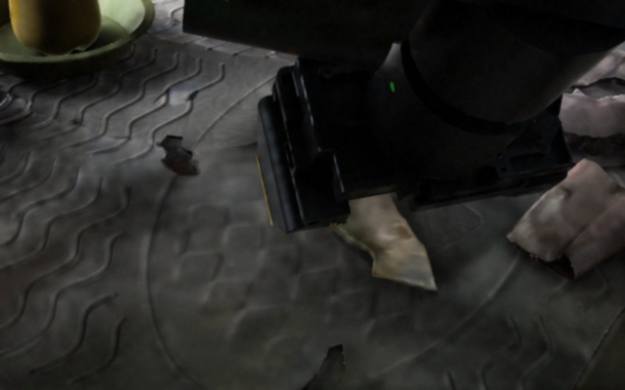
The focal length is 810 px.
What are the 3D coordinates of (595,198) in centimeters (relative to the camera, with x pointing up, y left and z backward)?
(-0.2, -15.2, -43.4)

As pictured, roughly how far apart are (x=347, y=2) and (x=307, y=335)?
0.194 m

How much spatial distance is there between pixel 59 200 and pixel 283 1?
260 millimetres

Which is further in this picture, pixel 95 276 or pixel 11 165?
pixel 11 165

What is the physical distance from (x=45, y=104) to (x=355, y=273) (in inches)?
9.36

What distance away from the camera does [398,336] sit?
371mm

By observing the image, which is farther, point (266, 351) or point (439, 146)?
point (266, 351)

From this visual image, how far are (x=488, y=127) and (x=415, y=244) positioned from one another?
0.140 m

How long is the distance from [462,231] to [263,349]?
13.4cm

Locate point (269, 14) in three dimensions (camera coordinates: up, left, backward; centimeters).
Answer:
(4.9, 1.2, -21.6)

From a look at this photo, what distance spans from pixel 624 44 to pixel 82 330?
466mm

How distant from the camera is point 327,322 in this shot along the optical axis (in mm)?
376

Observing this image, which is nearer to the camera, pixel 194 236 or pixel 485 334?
pixel 485 334

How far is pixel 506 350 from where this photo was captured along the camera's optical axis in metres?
0.368

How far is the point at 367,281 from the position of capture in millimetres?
399

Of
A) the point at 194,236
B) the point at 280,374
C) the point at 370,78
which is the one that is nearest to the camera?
the point at 370,78

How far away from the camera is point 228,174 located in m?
0.461

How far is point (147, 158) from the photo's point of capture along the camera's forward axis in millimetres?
469

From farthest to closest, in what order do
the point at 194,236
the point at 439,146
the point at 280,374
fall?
the point at 194,236, the point at 280,374, the point at 439,146

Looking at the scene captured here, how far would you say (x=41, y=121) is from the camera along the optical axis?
493 millimetres

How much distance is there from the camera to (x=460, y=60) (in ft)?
0.775

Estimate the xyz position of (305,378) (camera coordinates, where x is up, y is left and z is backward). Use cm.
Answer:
(-7.9, 0.3, -34.8)

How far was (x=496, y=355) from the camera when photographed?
365 millimetres
